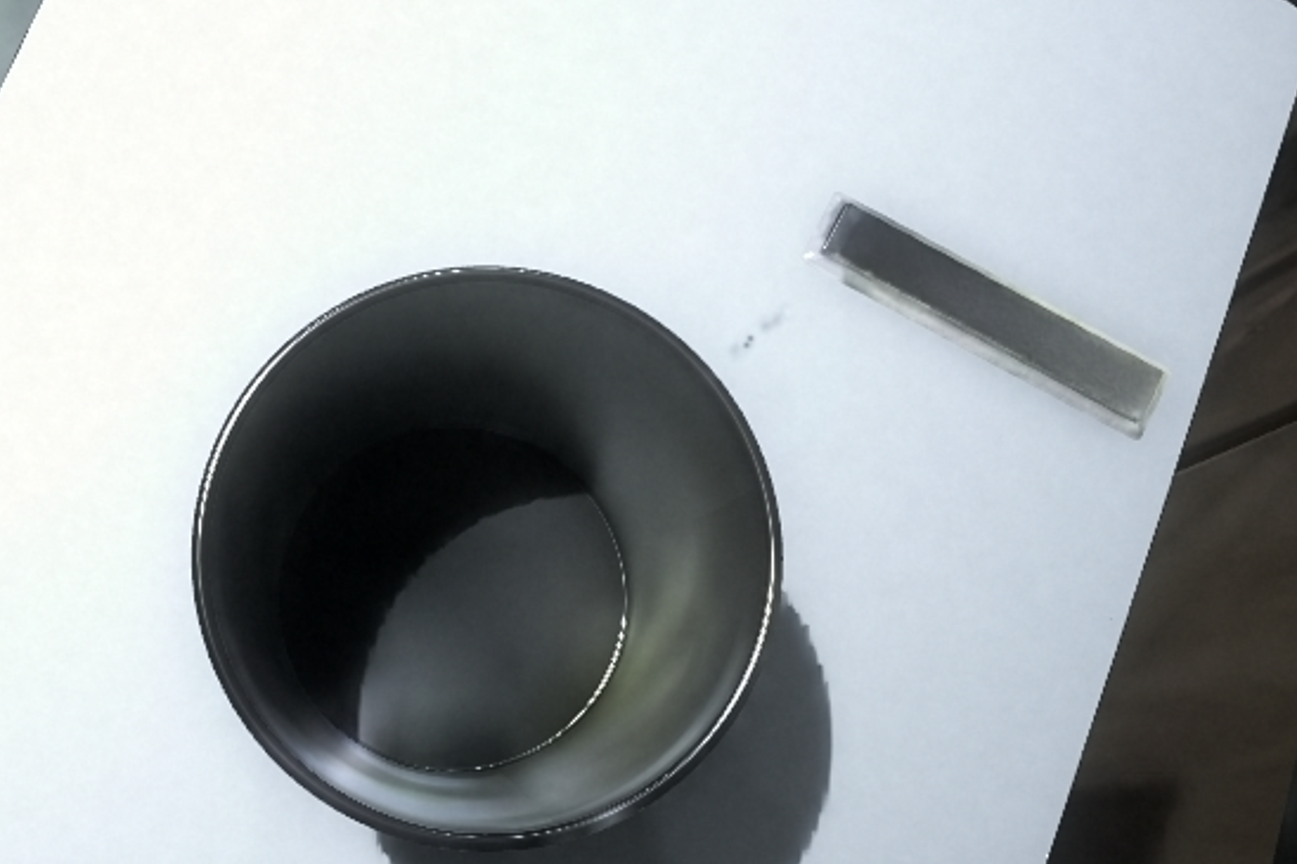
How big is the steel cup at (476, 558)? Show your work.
True span ≈ 7.2 cm
Edges: (191, 558), (782, 558)
Span in pixels = 782 - 191 = 591 px
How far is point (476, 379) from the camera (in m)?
0.26
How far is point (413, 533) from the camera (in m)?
0.28
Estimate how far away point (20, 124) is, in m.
0.29
